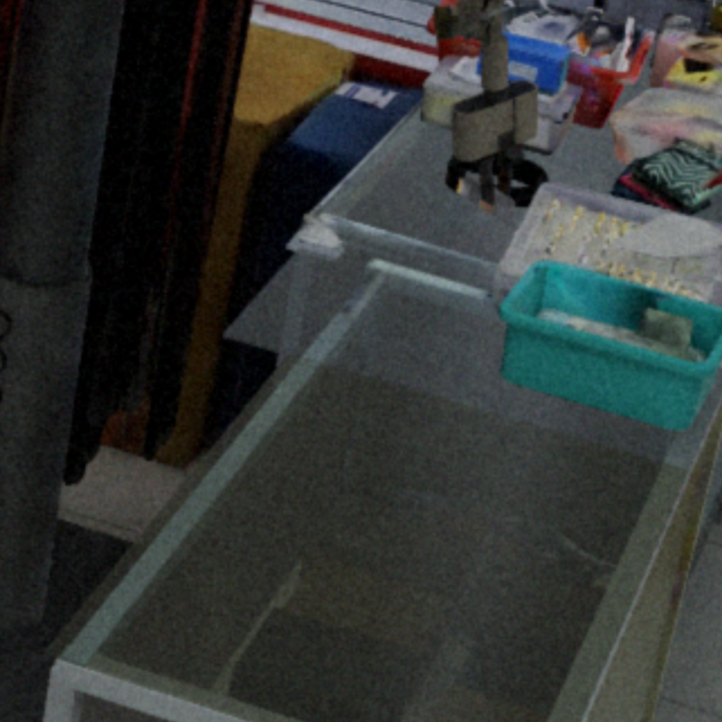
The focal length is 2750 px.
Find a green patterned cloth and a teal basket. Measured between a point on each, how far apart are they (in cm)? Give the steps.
Green patterned cloth: at (680, 183), depth ~ 436.3 cm
Teal basket: at (644, 347), depth ~ 380.4 cm
Gap across the image ~ 24.6 cm
Depth gap = 436.3 - 380.4 = 55.9 cm
Straight-line distance = sqrt(gap across the image**2 + depth gap**2) = sqrt(24.6**2 + 55.9**2) = 61.1 cm
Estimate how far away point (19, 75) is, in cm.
370.1
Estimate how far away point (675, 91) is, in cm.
473.6
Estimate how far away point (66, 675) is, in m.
2.99
